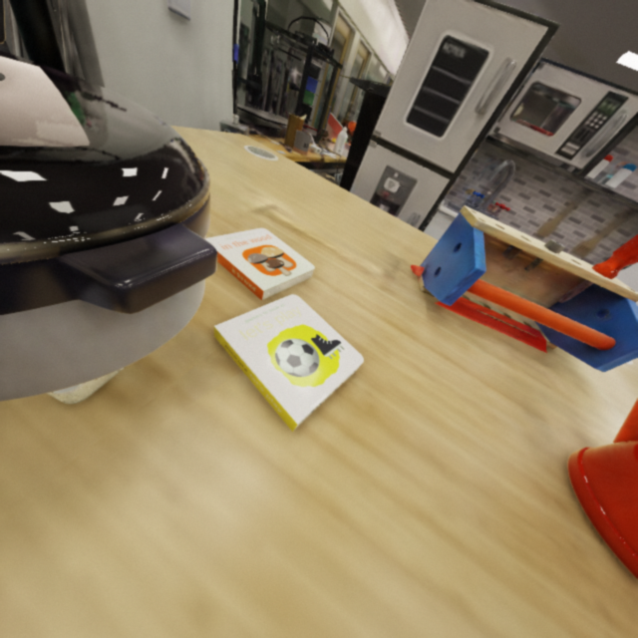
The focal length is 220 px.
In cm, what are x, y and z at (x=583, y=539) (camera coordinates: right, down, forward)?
(20.3, 16.9, 17.1)

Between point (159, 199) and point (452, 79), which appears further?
point (452, 79)

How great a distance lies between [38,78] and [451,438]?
299mm

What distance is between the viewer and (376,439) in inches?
6.77

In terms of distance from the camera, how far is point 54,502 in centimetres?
10.2

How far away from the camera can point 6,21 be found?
0.531m

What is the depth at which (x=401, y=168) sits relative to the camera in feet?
2.311

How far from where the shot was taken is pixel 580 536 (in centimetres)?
17.2

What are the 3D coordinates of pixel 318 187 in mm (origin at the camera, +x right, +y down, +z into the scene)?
(-1, -334, 571)

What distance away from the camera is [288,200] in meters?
0.445

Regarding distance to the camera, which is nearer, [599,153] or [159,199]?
[159,199]

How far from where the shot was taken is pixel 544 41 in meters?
0.483

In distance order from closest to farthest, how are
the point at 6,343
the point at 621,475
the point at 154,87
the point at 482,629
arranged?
the point at 6,343 < the point at 482,629 < the point at 621,475 < the point at 154,87

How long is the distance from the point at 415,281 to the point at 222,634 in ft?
1.329

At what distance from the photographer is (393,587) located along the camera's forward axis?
0.392ft

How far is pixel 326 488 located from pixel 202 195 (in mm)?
168

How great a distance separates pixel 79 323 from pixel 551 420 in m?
0.399

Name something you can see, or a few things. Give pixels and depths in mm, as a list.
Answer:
- white board book (276, 264): 261 mm
- red toy screwdriver (630, 251): 284 mm
- grey pot (127, 321): 76 mm
